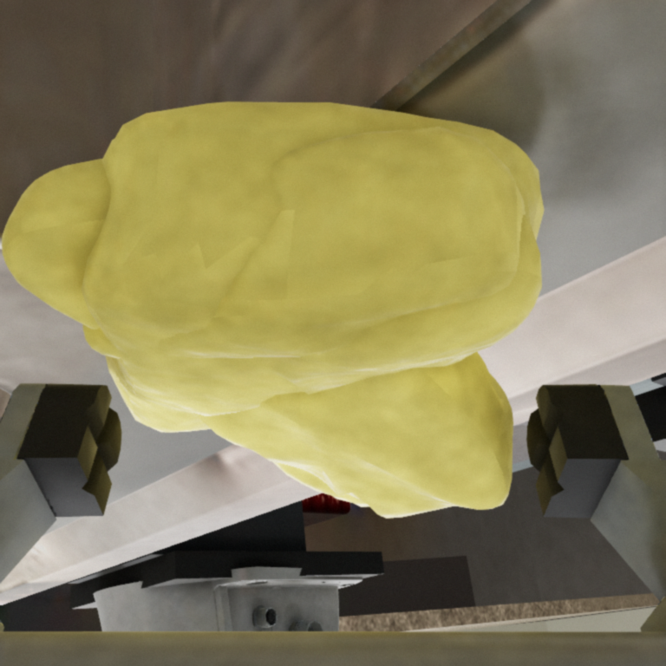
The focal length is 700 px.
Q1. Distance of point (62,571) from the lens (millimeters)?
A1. About 391 mm

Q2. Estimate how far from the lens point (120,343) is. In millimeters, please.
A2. About 100 mm

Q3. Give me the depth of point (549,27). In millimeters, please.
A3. About 94 mm

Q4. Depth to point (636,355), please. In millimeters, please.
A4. About 171 mm

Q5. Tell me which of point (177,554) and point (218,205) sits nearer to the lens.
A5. Point (218,205)

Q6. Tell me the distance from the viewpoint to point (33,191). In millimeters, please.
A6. About 88 mm

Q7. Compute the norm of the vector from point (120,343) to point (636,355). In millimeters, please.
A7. About 127 mm

